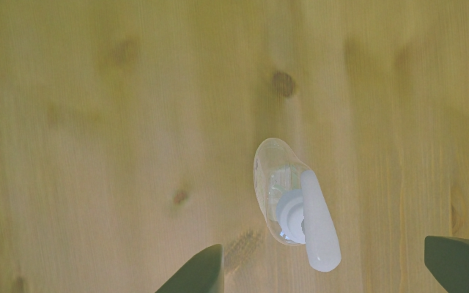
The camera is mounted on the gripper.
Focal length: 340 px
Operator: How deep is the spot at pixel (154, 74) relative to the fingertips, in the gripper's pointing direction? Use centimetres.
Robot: 19.3 cm in the pointing direction.
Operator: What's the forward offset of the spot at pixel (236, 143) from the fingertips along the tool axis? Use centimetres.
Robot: Approximately 19.4 cm.
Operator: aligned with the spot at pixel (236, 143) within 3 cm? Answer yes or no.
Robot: no
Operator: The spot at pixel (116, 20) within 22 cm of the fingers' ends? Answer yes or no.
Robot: no
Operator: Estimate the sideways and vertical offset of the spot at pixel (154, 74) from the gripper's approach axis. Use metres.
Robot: It's 0.112 m to the left and 0.100 m up.
